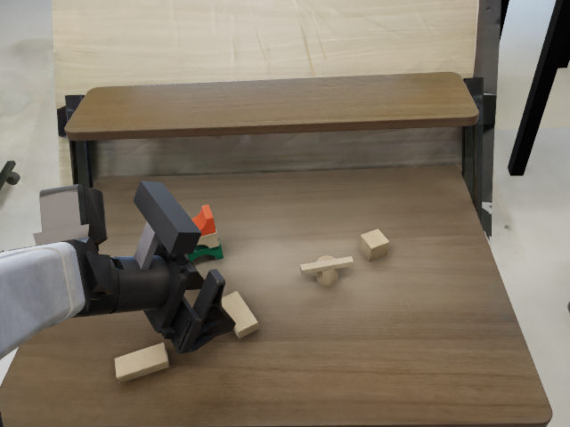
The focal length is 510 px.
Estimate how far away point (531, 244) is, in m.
1.684
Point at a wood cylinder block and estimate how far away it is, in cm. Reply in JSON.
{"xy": [329, 279], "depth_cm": 68.7}
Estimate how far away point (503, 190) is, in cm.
189.0
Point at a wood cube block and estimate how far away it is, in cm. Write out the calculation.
Location: (377, 246)
Edge pixels: (360, 250), (387, 240)
Size in the image = sqrt((387 - 360)**2 + (250 - 240)**2) = 29 px
Real size ~ 4.3 cm
Depth = focal length * real size / size in the image = 510 * 4.3 / 29 = 75.6 cm
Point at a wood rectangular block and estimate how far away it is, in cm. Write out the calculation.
Location: (137, 360)
Edge pixels: (115, 371), (167, 354)
Size in the image = sqrt((167 - 115)**2 + (371 - 354)**2) = 55 px
Real size ~ 6.1 cm
Depth = focal length * real size / size in the image = 510 * 6.1 / 55 = 56.6 cm
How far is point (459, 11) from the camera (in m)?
0.852
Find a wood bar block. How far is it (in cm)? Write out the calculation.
Location: (329, 263)
Edge pixels: (300, 269), (353, 260)
Size in the image = sqrt((353 - 300)**2 + (269 - 260)**2) = 54 px
Real size ~ 7.1 cm
Depth = focal length * real size / size in the image = 510 * 7.1 / 54 = 67.1 cm
